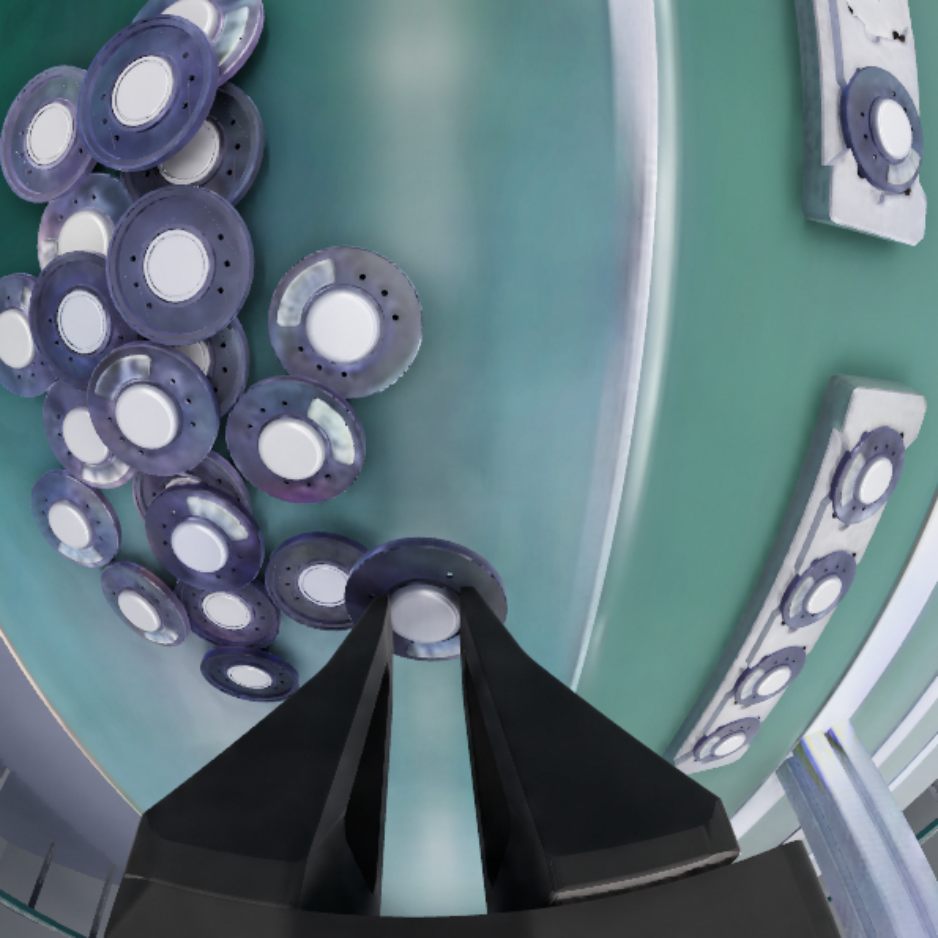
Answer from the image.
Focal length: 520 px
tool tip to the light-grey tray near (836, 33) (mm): 188
